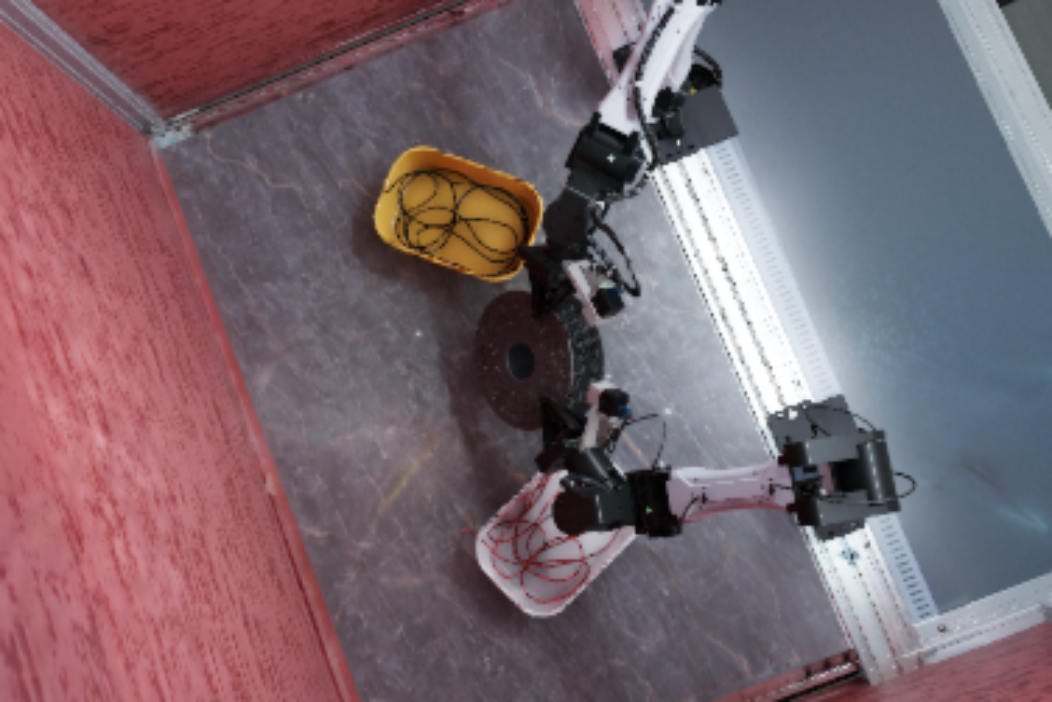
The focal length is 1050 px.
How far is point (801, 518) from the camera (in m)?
1.12
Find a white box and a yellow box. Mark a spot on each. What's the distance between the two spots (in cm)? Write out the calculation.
White box: pixel (597, 541), depth: about 156.8 cm
Yellow box: pixel (429, 160), depth: about 163.9 cm
Difference in the image plane: about 63.4 cm
Depth difference = 163.9 - 156.8 = 7.1 cm
Total distance = sqrt(difference in the image plane^2 + depth difference^2) = sqrt(63.4^2 + 7.1^2) = 63.8 cm
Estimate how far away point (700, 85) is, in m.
1.65
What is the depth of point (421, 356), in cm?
162.8
